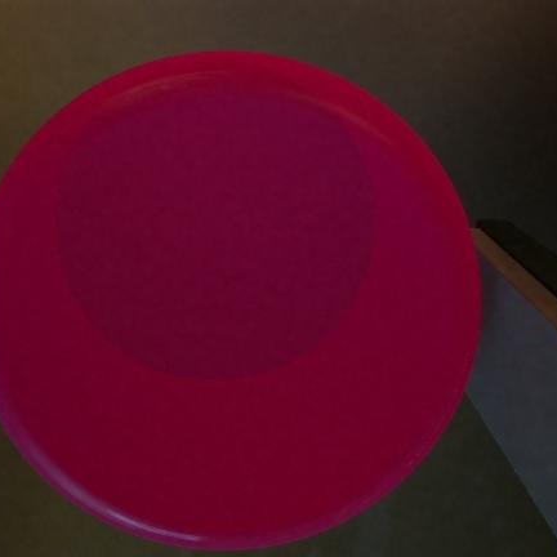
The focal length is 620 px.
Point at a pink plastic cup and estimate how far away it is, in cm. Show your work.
Pixel: (123, 292)
Endpoints: (224, 50), (224, 550)
Size in the image = 550 - 50 = 500 px
Real size: about 5.4 cm
Depth = focal length * real size / size in the image = 620 * 5.4 / 500 = 6.7 cm
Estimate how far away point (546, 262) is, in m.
0.070
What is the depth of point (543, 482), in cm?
6.0
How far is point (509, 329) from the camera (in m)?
0.067
